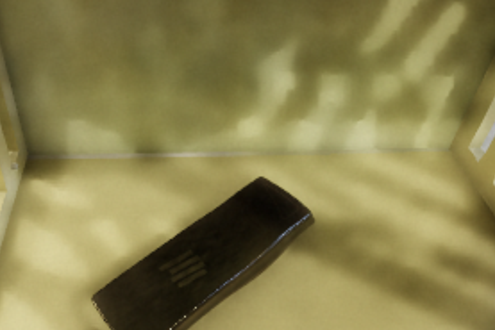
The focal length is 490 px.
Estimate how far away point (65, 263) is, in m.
0.33
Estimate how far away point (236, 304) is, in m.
0.31
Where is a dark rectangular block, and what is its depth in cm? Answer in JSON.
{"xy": [193, 288], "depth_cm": 29.6}
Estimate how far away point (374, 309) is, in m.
0.32
